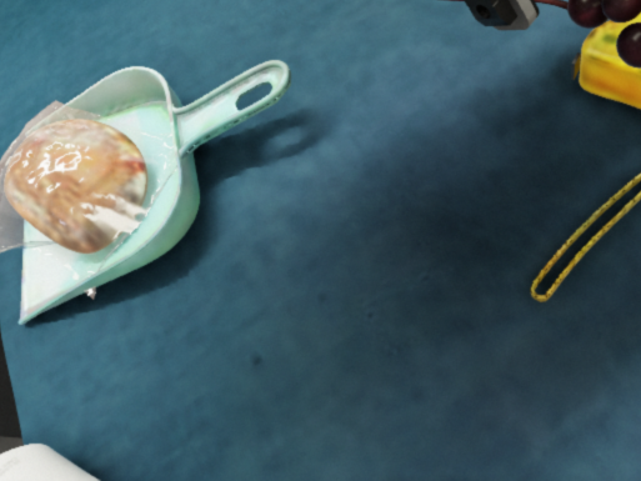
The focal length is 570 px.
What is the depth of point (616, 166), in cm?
29.6
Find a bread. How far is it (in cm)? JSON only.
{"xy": [58, 168], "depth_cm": 32.9}
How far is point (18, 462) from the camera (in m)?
0.262
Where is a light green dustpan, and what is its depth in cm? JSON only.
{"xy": [44, 282], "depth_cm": 34.7}
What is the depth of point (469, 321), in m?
0.280
